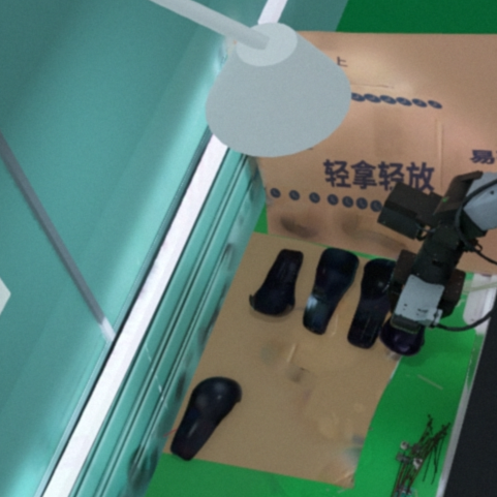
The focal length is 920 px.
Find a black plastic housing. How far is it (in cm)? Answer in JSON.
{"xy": [334, 262], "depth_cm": 151.3}
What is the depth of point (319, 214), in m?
1.506
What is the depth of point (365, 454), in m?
1.349
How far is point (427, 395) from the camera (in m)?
1.381
